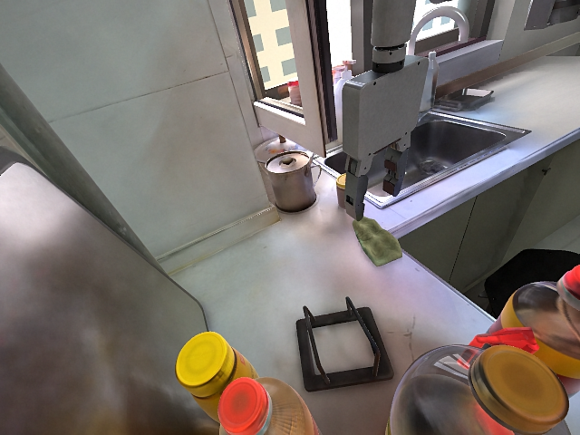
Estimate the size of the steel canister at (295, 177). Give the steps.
Real size ≈ 19.1 cm
Edge pixels: (288, 151), (305, 210)
Size in the image = √((305 - 288)² + (210 - 151)²) = 61 px
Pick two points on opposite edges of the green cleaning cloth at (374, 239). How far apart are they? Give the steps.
Real size ≈ 7.5 cm
Edge pixels: (361, 246), (389, 232)
Size in the image = √((389 - 361)² + (246 - 232)²) = 31 px
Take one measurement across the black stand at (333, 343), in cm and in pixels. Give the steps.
Real size ≈ 14.3 cm
Edge pixels: (299, 349), (380, 336)
Size in the image = √((380 - 299)² + (349 - 336)²) = 82 px
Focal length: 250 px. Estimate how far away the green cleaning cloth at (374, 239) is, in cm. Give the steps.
Distance from the camera = focal length · real size / size in the image = 250 · 7.5 / 31 = 60.5 cm
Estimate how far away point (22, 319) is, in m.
0.194
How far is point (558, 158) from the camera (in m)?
0.963
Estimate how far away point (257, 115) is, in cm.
92.0
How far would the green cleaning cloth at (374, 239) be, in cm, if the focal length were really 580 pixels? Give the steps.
Distance from the camera = focal length · real size / size in the image = 580 · 7.5 / 31 = 140.3 cm
